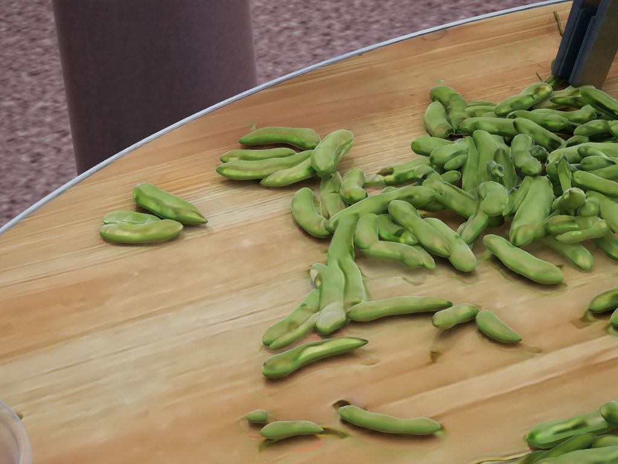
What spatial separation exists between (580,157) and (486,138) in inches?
2.15

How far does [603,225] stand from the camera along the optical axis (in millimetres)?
1140

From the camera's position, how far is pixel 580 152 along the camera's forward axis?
1.183 metres

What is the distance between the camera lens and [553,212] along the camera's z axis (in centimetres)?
116.3

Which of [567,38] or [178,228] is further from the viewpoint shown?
[567,38]

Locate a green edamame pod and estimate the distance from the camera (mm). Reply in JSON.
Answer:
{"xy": [544, 90], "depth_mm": 1272}

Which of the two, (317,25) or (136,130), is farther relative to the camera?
(317,25)

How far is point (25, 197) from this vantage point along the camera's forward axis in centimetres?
270.7

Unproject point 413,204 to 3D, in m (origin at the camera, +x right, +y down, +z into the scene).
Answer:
(0.057, -0.015, 1.177)

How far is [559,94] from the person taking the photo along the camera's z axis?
4.190 ft

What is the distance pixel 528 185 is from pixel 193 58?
75.3cm

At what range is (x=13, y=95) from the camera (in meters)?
2.937

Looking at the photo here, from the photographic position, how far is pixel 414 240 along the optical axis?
1155 mm

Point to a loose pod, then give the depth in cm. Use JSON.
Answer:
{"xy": [403, 301], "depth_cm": 111.1}

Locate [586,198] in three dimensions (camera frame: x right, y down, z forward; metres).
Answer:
(0.149, -0.018, 1.162)

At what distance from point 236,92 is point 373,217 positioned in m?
0.771

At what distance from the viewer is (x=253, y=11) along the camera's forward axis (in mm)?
3098

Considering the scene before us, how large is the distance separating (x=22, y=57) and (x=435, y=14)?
0.584 meters
